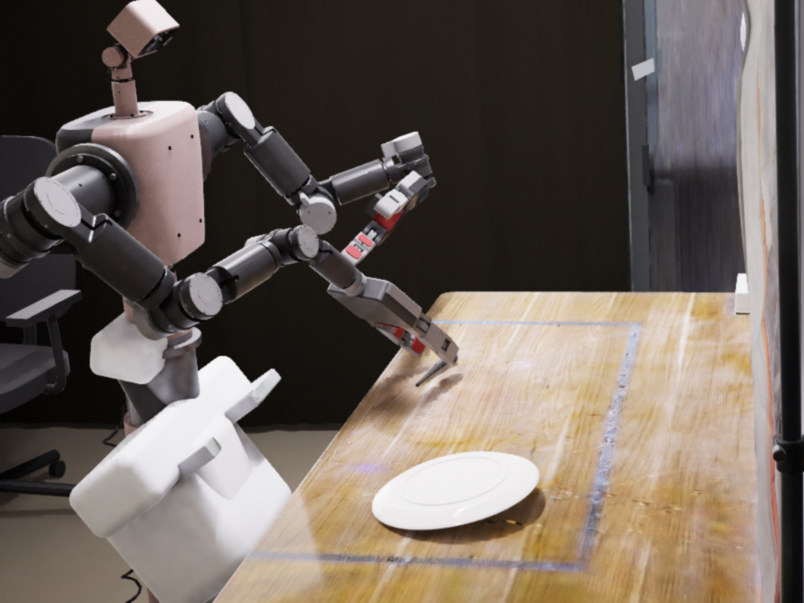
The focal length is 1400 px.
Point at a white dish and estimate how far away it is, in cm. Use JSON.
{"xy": [454, 503], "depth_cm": 205.8}
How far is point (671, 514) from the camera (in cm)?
205.4
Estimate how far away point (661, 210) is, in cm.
433.7
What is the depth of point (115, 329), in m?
2.520
